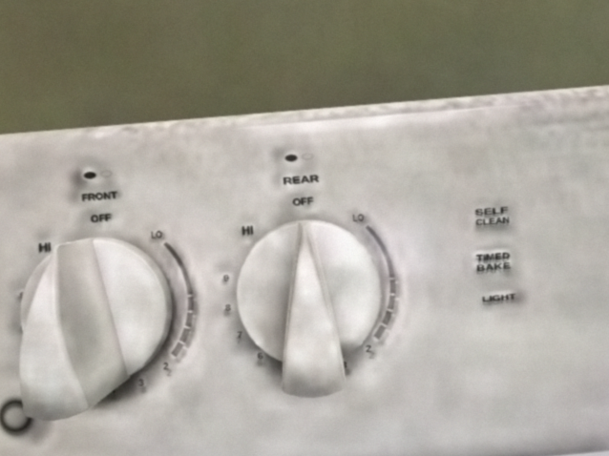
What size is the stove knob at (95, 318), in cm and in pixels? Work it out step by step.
Real size ≈ 5.0 cm
Opposite edges: (95, 237), (95, 404)
Size in pixels = 404 − 237 = 167 px
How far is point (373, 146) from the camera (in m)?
0.103
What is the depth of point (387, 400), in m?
0.102
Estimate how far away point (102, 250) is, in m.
0.095
